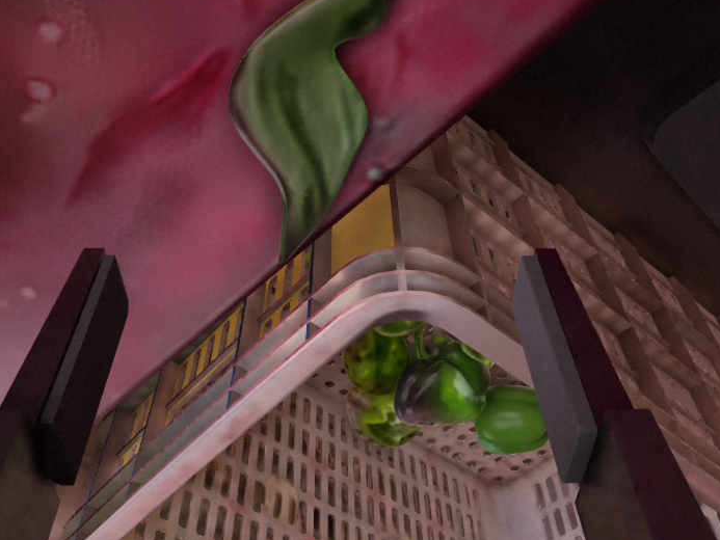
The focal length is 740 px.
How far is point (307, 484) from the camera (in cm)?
67.2
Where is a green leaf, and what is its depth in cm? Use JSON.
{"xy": [316, 129], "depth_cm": 18.4}
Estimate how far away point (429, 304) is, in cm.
32.3
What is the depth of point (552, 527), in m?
0.79
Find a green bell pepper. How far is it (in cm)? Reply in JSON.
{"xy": [447, 382], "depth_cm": 67.2}
